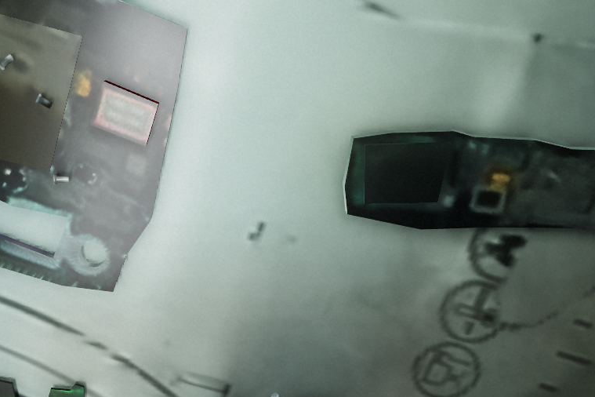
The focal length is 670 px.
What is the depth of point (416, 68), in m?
0.15
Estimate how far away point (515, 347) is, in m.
0.17
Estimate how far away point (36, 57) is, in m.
0.15
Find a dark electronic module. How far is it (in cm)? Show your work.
Pixel: (486, 192)
Opposite edges: (490, 135), (490, 227)
Size in the image = 227 - 135 = 92 px
Actual size ≈ 2.2 cm
Distance = focal length × actual size / size in the image = 670 × 2.2 / 92 = 16.0 cm
